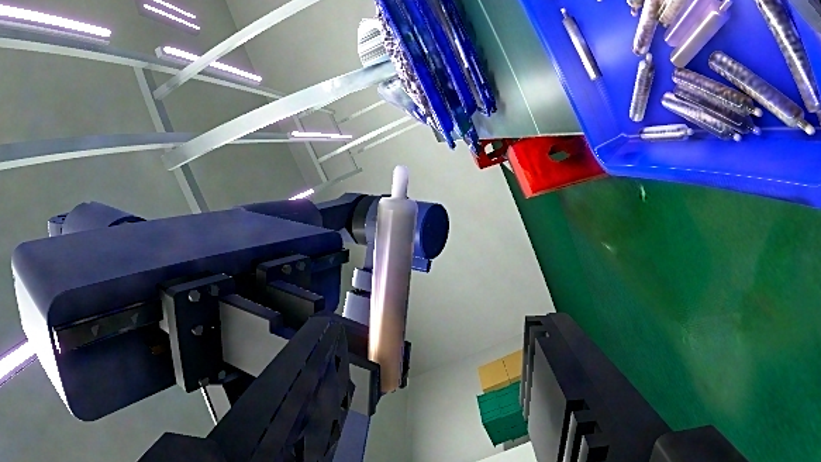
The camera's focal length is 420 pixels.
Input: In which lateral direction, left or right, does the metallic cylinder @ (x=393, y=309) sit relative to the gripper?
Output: The answer is left.
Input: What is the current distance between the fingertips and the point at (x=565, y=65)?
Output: Something like 0.326 metres.
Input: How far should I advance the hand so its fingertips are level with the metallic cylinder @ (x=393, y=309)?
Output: Approximately 0.045 metres.
